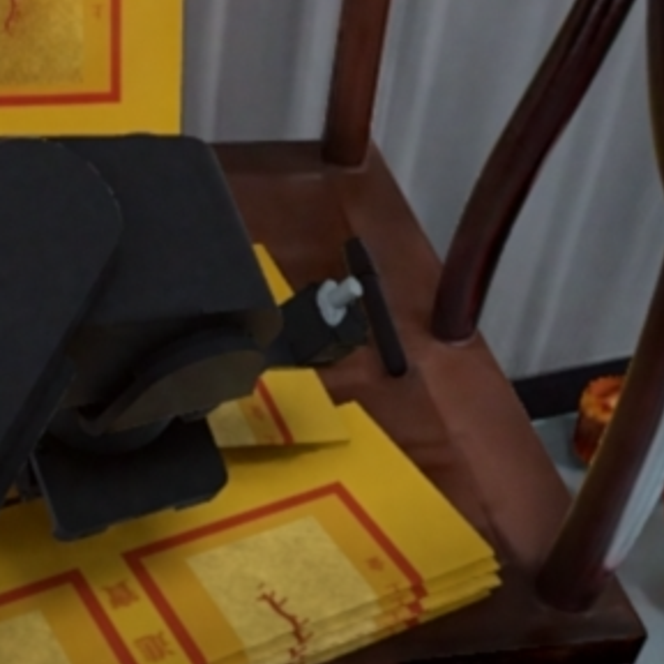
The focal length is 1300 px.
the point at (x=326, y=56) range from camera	106cm
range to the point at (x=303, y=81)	107cm
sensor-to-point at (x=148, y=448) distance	45cm
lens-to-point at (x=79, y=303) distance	31cm
